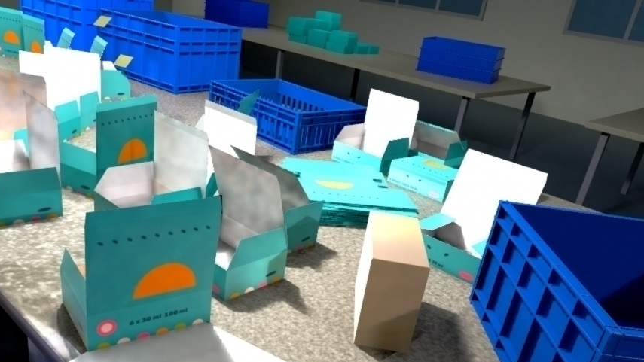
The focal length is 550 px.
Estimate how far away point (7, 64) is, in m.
2.51
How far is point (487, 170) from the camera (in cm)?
125.6
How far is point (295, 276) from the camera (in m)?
1.07
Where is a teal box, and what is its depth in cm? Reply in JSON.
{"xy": [143, 272], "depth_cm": 77.9}
